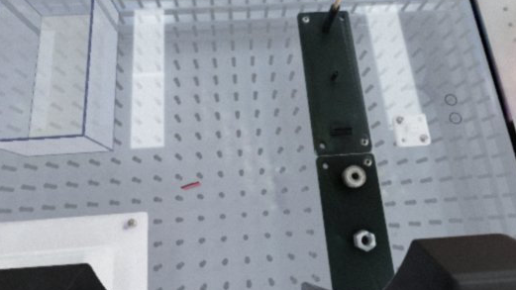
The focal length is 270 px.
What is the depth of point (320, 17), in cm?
36.2
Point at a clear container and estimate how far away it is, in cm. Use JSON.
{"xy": [48, 101], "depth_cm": 32.9}
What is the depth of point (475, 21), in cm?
38.7
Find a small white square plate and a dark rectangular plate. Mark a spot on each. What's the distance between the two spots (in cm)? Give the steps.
Small white square plate: at (401, 127), depth ~ 32.9 cm
Dark rectangular plate: at (327, 105), depth ~ 33.4 cm
Gap across the image ~ 9.4 cm
Depth gap = 33.4 - 32.9 = 0.5 cm
Distance = sqrt(gap across the image**2 + depth gap**2) = sqrt(9.4**2 + 0.5**2) = 9.4 cm
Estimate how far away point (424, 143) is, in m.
0.326
